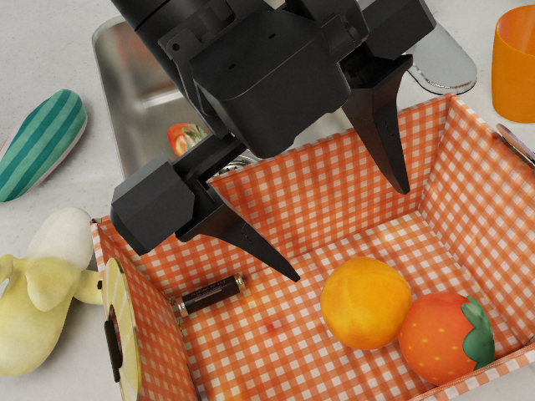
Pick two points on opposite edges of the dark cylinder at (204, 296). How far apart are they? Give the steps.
Actual span ≈ 4.9 cm
Endpoints: (178, 308), (243, 280)
Apparent span = √((243 - 178)² + (308 - 280)²) = 71 px
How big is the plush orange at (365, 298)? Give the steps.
Actual span ≈ 5.7 cm
Endpoints: (345, 344), (382, 262)
Apparent span = √((382 - 345)² + (344 - 262)²) = 90 px
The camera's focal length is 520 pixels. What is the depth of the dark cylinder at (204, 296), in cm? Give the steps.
Depth = focal length · actual span / apparent span = 520 · 4.9 / 71 = 35.9 cm
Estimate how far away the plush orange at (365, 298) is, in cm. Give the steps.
Depth = focal length · actual span / apparent span = 520 · 5.7 / 90 = 32.9 cm
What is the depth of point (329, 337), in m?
0.356
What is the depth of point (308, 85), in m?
0.197
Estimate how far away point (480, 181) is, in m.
0.350
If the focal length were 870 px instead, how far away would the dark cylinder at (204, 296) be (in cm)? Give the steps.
Depth = focal length · actual span / apparent span = 870 · 4.9 / 71 = 60.0 cm
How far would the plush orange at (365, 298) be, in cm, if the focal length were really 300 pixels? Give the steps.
Depth = focal length · actual span / apparent span = 300 · 5.7 / 90 = 19.0 cm
